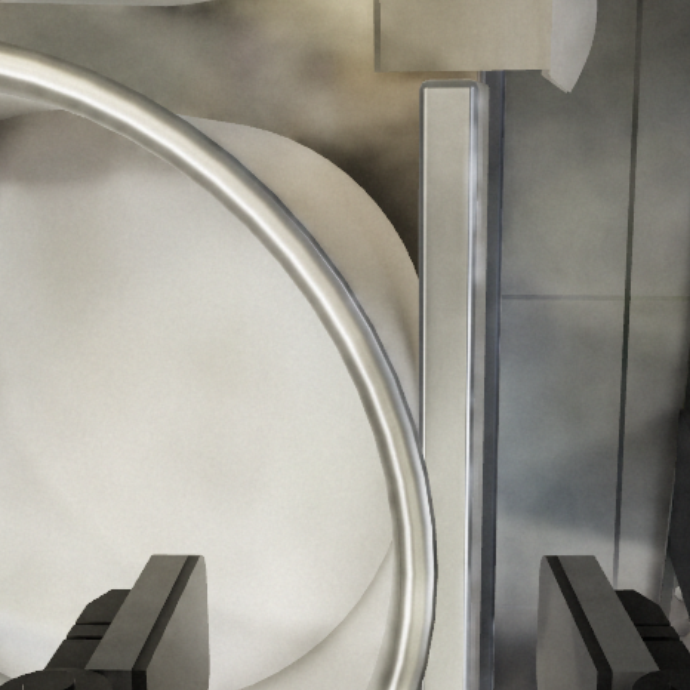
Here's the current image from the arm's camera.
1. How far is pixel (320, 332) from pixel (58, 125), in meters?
Looks like 0.052 meters.
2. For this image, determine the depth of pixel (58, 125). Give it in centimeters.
Maybe 17.3 centimeters.
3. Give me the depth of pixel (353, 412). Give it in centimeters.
About 17.5 centimeters.
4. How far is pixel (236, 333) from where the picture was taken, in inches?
About 6.8 inches from the camera.
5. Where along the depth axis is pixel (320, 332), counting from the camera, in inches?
Approximately 6.8 inches.
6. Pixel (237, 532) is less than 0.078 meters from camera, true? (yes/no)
No
